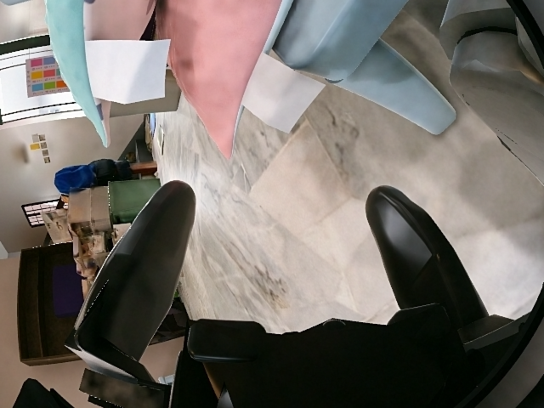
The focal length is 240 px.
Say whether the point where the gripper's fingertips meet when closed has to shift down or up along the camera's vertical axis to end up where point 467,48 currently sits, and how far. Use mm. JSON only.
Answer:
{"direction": "up", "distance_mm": 48}

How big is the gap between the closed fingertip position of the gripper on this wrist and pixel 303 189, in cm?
47.9

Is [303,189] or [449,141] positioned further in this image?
[303,189]

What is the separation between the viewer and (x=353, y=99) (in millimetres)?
421

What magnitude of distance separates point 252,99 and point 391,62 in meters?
0.116

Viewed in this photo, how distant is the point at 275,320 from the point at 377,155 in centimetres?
63.1

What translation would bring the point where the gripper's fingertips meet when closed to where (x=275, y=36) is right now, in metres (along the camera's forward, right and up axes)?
(0.029, -0.001, 0.104)

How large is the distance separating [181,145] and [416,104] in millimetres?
1444

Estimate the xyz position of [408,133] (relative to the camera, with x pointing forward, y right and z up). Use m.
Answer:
(0.343, 0.223, 0.116)

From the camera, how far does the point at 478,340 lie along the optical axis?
2.9 centimetres

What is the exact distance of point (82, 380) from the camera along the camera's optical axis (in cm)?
3.6

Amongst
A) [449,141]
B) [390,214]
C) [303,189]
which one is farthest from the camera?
[303,189]

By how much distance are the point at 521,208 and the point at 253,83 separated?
1.202 feet

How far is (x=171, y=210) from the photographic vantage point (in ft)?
0.259

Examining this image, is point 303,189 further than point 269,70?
Yes

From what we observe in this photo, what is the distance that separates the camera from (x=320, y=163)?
52.1cm

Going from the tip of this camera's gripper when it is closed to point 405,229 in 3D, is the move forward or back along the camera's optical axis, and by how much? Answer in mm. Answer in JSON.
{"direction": "back", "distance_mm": 34}

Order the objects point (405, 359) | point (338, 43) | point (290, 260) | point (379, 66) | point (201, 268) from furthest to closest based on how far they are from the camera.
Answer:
point (201, 268) > point (290, 260) > point (379, 66) > point (338, 43) > point (405, 359)

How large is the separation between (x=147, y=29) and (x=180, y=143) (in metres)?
0.932

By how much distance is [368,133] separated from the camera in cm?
40.8

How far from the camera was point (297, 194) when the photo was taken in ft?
1.962

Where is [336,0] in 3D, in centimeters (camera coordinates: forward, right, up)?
(10.1, 3.7, 11.7)

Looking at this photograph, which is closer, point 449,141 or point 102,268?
point 102,268

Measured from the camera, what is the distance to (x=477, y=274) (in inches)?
10.48

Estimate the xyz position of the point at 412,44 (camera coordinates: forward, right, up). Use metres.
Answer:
(0.295, 0.233, 0.264)

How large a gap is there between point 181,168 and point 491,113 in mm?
1581

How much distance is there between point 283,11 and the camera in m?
0.116
